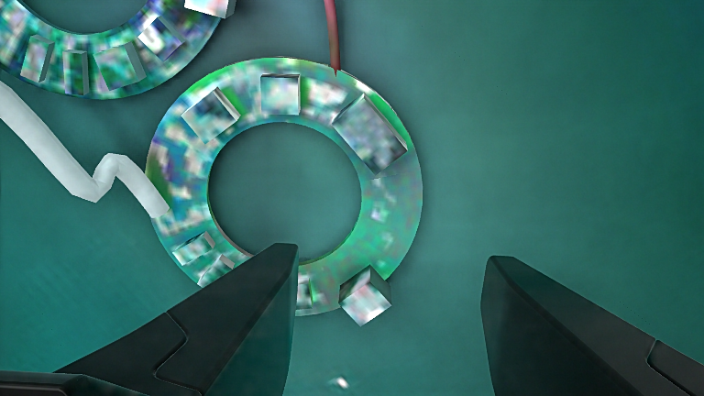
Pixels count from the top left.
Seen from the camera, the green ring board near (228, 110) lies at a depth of 12.6 centimeters.
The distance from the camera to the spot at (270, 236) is 14.3 centimeters.
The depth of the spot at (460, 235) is 14.2 centimeters.
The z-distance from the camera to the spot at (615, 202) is 13.8 centimeters.
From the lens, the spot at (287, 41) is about 12.7 centimeters away.
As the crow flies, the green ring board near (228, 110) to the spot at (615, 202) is 8.3 centimeters.
